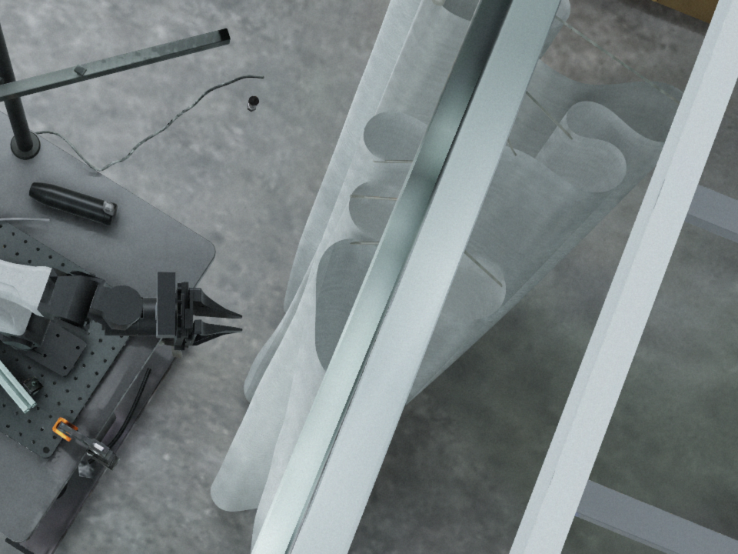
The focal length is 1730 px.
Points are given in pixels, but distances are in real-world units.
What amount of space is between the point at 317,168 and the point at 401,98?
225.3cm

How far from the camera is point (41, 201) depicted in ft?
9.753

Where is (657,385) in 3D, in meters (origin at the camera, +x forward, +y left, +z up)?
(3.989, -0.663, -0.248)

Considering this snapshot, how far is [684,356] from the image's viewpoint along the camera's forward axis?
4008 mm

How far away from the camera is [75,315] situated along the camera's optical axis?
8.150 ft

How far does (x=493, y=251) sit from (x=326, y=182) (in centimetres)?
100.1

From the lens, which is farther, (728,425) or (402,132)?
(728,425)

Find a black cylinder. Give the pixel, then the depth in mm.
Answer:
[64,198], 2965 mm

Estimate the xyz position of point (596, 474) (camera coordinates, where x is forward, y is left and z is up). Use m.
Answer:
(3.933, -0.517, -0.447)

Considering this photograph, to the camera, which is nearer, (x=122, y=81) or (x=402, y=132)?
(x=402, y=132)

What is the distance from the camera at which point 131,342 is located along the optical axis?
2953mm

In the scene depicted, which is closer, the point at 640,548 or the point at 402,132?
the point at 402,132

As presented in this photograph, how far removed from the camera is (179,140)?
13.271 ft

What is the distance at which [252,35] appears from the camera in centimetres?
411.5

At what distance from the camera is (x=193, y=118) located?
159.83 inches

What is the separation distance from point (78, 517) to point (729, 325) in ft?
5.097

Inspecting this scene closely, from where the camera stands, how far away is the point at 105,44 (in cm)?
408.6

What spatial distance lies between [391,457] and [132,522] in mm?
596
